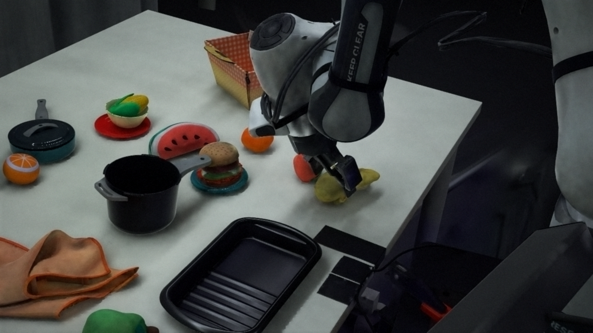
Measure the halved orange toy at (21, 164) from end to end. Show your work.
Actual span: about 5.2 cm
Edges: (21, 153), (21, 183)
Apparent span = 183 - 153 = 30 px
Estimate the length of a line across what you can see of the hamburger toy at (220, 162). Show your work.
Actual span: about 8.0 cm
Edges: (217, 188), (223, 142)
Apparent span = sqrt((223 - 217)^2 + (188 - 142)^2) = 46 px
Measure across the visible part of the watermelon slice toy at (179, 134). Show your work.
Actual span: about 5.6 cm
Edges: (176, 123), (185, 152)
Apparent span = sqrt((185 - 176)^2 + (152 - 123)^2) = 30 px
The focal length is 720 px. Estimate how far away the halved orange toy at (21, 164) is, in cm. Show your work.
Depth = focal length * actual span / apparent span = 720 * 5.2 / 30 = 124.8 cm
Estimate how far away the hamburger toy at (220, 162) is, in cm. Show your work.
Depth = focal length * actual span / apparent span = 720 * 8.0 / 46 = 125.2 cm
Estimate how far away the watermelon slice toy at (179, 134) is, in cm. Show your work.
Depth = focal length * actual span / apparent span = 720 * 5.6 / 30 = 134.4 cm
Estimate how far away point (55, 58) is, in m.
1.64
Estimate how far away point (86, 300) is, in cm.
99.5
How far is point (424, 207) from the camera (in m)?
1.73
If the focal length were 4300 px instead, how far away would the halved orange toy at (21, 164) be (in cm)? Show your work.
Depth = focal length * actual span / apparent span = 4300 * 5.2 / 30 = 745.3 cm
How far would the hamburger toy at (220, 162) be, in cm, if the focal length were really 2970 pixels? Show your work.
Depth = focal length * actual span / apparent span = 2970 * 8.0 / 46 = 516.5 cm
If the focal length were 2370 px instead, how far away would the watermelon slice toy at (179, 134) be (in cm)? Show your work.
Depth = focal length * actual span / apparent span = 2370 * 5.6 / 30 = 442.4 cm
